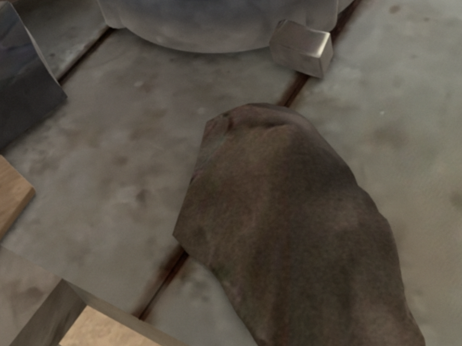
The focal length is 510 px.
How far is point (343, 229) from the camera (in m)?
0.295
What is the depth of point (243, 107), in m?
0.372
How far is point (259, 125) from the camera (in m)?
0.347
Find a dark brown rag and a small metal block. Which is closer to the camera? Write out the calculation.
Dark brown rag: pixel (251, 210), depth ≈ 31.2 cm
Small metal block: pixel (298, 56), depth ≈ 37.5 cm
Comparison: 31.2 < 37.5
Answer: dark brown rag
